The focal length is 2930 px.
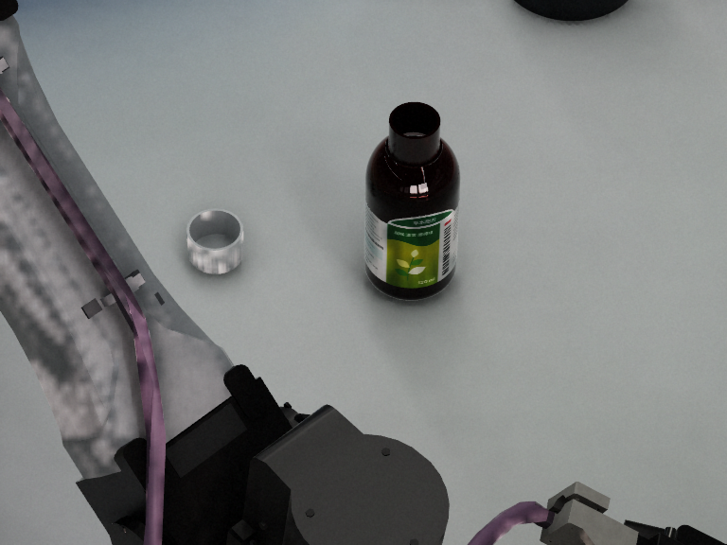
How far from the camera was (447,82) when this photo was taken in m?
1.631

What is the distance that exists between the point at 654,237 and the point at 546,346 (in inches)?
3.80

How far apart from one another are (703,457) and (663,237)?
0.146 metres

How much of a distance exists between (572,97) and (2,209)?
59.1cm

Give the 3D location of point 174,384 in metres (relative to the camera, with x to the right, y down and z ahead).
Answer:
(-0.072, 0.043, 1.113)

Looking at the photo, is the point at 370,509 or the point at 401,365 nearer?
the point at 370,509

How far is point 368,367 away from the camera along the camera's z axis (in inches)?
58.97

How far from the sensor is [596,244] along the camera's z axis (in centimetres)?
155.4

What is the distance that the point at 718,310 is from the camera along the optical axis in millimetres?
1525

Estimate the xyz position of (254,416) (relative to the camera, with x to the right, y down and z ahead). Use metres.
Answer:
(-0.042, 0.055, 1.124)

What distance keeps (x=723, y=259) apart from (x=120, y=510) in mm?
515

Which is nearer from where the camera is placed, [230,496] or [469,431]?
[230,496]

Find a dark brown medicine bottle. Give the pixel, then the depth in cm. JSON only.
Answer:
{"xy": [404, 232], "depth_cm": 148.1}

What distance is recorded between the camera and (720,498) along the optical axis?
1.446m

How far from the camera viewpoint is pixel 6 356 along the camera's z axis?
150.1 cm

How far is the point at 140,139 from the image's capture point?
1601 mm

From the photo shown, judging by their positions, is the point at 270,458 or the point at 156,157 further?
the point at 156,157

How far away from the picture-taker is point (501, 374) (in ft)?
4.908
